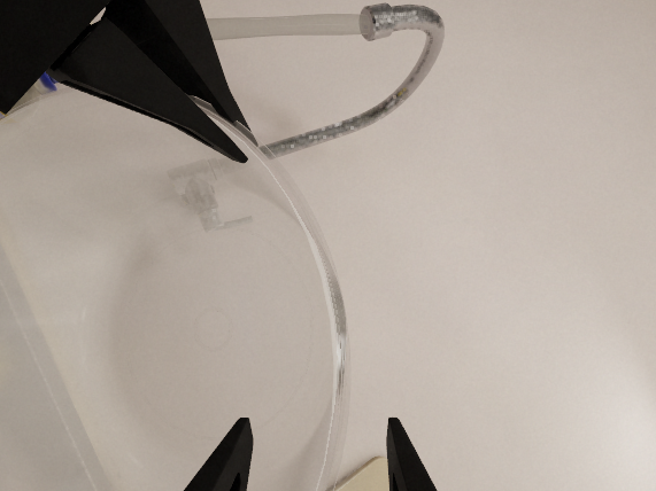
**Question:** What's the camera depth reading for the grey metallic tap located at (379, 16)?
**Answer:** 26 cm.

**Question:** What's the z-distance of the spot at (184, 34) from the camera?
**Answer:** 12 cm.

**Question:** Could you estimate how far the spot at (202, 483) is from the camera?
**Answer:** 9 cm.

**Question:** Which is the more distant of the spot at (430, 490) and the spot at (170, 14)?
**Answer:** The spot at (170, 14).

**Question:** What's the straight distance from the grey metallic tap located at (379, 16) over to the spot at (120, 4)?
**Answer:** 19 cm.

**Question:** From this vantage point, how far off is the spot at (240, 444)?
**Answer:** 10 cm.

